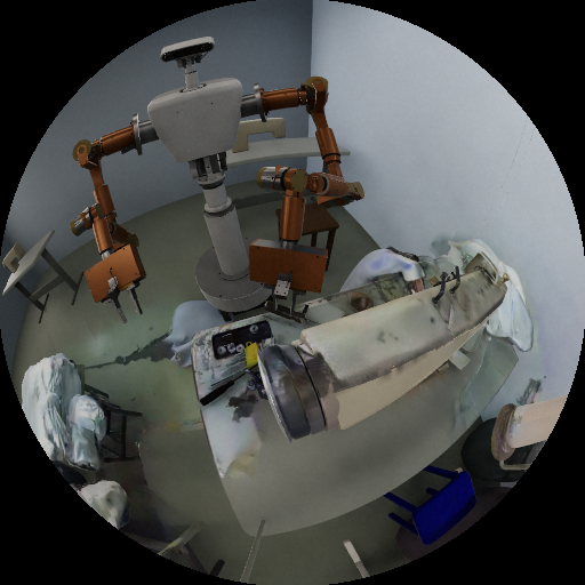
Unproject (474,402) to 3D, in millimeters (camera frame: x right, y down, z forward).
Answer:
(536, 324, 360)

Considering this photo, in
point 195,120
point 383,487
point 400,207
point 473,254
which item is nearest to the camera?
point 383,487

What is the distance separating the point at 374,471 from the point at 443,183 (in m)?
1.505

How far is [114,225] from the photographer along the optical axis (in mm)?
429

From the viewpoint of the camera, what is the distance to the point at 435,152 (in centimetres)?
86.5

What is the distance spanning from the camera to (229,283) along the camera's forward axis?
45.55 inches

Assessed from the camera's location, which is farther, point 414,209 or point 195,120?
point 414,209

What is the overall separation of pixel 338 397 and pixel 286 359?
72 mm

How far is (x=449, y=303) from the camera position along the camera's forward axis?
0.249 meters

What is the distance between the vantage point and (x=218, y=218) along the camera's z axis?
2.800ft

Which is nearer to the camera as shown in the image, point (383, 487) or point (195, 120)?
point (383, 487)

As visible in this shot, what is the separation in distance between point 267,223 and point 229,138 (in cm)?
148.3

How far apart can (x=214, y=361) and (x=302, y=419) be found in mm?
346

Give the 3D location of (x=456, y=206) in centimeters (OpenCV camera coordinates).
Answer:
(103.8, -54.6, 90.6)

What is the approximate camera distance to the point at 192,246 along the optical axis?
1845 millimetres

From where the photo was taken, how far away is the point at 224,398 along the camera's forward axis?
40.7cm

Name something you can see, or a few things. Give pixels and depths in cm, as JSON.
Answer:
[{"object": "sewing machine handwheel", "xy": [269, 366], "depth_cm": 20.4}, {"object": "smooth white curved form", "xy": [399, 263], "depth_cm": 56.4}, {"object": "dark parts tray", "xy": [219, 339], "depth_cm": 50.6}, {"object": "cream sewing machine", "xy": [357, 385], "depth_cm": 19.3}]

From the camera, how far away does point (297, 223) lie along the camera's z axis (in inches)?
14.04
